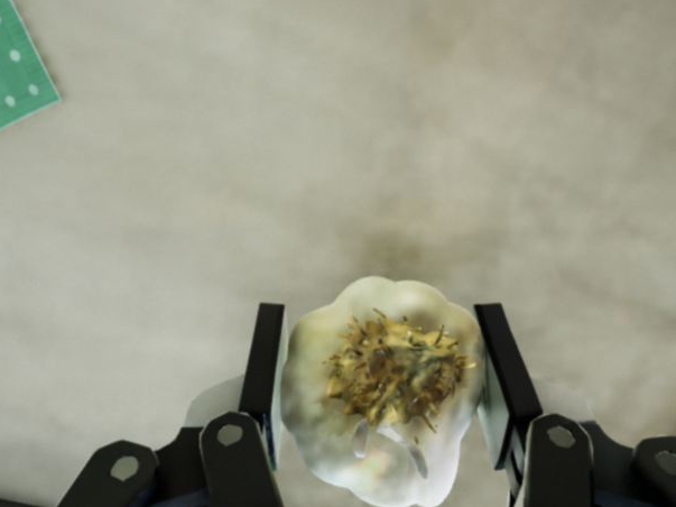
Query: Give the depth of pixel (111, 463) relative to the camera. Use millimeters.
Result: 100 mm.
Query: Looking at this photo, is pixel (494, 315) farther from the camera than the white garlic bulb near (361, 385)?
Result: Yes.
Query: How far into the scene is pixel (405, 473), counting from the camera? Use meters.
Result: 0.114 m.
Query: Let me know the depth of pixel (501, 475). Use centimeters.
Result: 22.1 cm.
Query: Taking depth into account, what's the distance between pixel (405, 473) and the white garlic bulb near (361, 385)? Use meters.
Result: 0.021 m.
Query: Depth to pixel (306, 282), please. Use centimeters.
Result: 17.7 cm.
